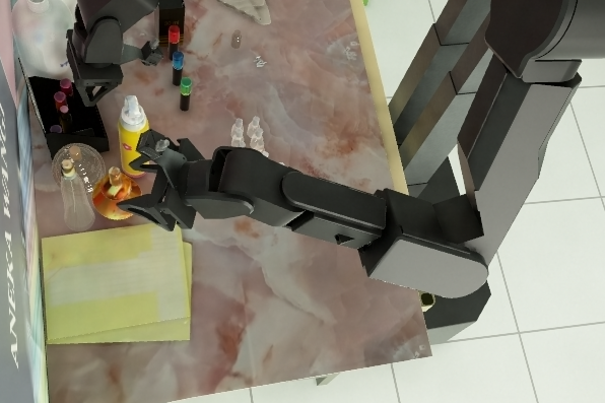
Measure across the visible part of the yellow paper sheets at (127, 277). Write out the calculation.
Actual size ≈ 22.9 cm
Opposite edges: (44, 289), (185, 269)
Size in pixels = √((185 − 44)² + (289 − 269)²) = 142 px
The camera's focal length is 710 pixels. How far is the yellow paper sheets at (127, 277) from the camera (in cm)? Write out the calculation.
Depth = focal length × actual size ÷ size in pixels = 710 × 22.9 ÷ 142 = 114.5 cm
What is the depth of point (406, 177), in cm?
142.0
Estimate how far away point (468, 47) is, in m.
1.09
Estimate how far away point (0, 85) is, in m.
0.94
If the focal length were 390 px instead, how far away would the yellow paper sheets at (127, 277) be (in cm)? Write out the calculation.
Depth = focal length × actual size ÷ size in pixels = 390 × 22.9 ÷ 142 = 62.9 cm
